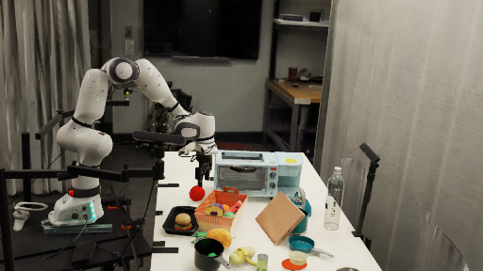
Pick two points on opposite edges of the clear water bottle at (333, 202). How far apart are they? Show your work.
Real size: about 27.1 cm
Opposite edges: (330, 230), (337, 173)
Size in pixels = sqrt((337 - 330)^2 + (230 - 173)^2) = 57 px
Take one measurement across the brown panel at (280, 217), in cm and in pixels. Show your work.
Real size: about 18.5 cm
Opposite edges: (265, 233), (294, 204)
Size in pixels = sqrt((294 - 265)^2 + (233 - 204)^2) = 41 px
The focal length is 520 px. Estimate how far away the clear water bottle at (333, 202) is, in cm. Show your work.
Depth = focal length * real size / size in pixels = 520 * 27.1 / 57 = 247.2 cm
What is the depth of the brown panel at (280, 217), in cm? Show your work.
Depth = focal length * real size / size in pixels = 520 * 18.5 / 41 = 234.6 cm
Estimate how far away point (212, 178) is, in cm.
284.0
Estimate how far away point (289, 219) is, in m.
2.247
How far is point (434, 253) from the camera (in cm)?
249.6
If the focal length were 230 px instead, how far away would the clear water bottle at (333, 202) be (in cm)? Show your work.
Depth = focal length * real size / size in pixels = 230 * 27.1 / 57 = 109.4 cm
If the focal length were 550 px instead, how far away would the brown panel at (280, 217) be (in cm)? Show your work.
Depth = focal length * real size / size in pixels = 550 * 18.5 / 41 = 248.2 cm
